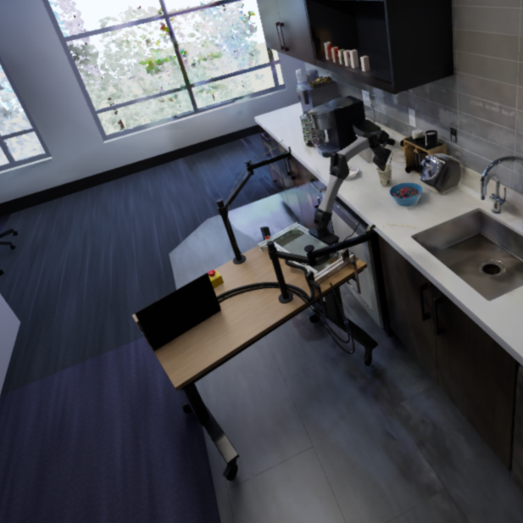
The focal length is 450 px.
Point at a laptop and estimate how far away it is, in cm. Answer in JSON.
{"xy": [194, 308], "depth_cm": 206.5}
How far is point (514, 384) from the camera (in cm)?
162.9
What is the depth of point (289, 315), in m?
2.072
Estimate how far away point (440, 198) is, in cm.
240.7
